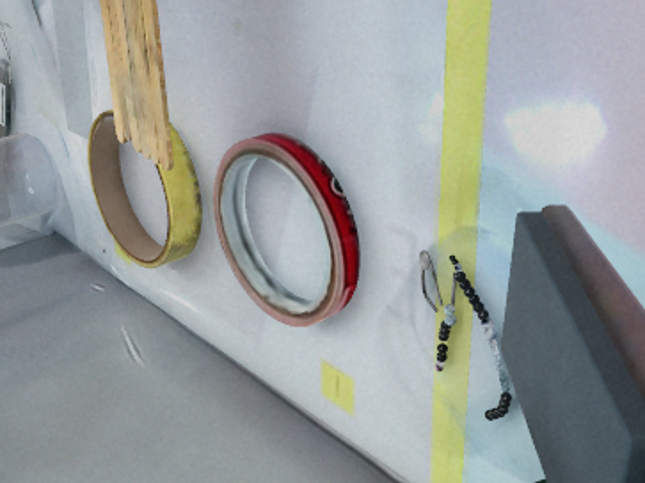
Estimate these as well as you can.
further back: the red tape roll seen at column 270, row 290 or the black bead bracelet seen at column 493, row 416: The red tape roll.
distance camera to the yellow tape roll seen at column 103, row 139: 491mm.
measured depth of the spot at pixel column 590, row 322: 96mm.
lens-to-spot at pixel column 567, row 306 distance: 98mm.
3D dist the yellow tape roll seen at column 103, row 139 to the black bead bracelet seen at column 493, row 416: 264mm.
sensor-to-spot at pixel column 127, row 121 distance: 322mm.
lens-to-spot at pixel column 150, row 52 distance: 282mm.
